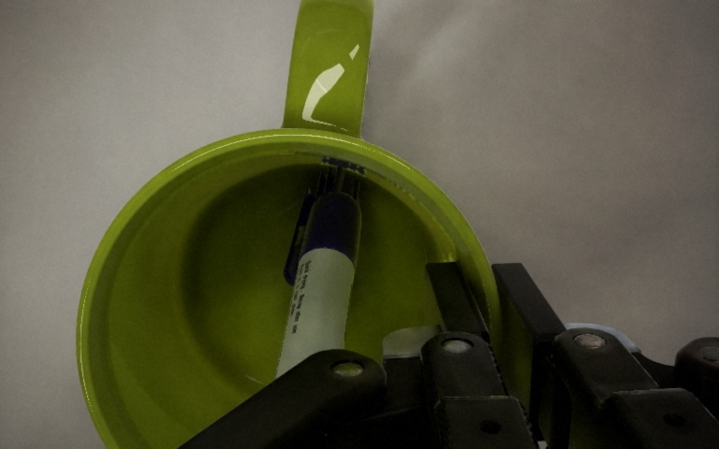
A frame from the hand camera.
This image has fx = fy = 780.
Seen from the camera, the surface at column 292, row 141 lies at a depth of 15.2 cm.
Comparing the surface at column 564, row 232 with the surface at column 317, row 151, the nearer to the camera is the surface at column 317, row 151.
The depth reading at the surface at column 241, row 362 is 24.8 cm.
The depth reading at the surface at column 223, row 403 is 22.1 cm.
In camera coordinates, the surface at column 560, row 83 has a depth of 25.0 cm.
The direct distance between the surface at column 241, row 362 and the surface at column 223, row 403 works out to 2.8 cm.
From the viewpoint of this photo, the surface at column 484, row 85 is 24.9 cm away.
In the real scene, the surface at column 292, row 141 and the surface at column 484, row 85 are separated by 11.4 cm, point to point.
